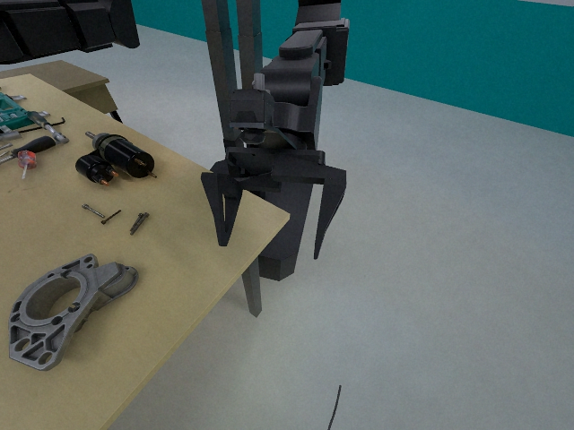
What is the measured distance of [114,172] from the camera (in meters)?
0.448

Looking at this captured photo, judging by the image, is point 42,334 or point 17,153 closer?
point 42,334

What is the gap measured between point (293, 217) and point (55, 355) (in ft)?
2.894

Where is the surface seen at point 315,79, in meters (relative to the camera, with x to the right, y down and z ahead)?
(0.030, -0.145, 0.230)

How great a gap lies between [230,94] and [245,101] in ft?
0.036

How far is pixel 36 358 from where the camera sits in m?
0.244

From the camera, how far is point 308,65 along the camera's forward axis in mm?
232

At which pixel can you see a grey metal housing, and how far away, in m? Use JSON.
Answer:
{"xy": [23, 322], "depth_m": 0.257}

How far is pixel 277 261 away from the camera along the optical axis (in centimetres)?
91.0

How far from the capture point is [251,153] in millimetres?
215

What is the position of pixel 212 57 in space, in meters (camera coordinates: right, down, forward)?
(-0.221, -0.464, 0.636)

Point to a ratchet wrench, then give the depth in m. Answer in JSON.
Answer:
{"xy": [43, 123], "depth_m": 0.559}

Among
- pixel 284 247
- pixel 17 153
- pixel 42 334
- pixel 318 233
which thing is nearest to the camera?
pixel 318 233

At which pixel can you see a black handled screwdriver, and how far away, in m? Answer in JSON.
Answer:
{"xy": [39, 143], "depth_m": 0.509}

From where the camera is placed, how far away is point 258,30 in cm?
60.6

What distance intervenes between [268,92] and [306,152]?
0.067 metres

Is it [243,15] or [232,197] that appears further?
[243,15]

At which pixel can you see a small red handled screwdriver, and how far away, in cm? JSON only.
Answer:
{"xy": [23, 156], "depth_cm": 47.4}

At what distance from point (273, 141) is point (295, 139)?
1.30 inches

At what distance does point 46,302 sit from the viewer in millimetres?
295

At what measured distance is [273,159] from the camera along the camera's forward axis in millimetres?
222
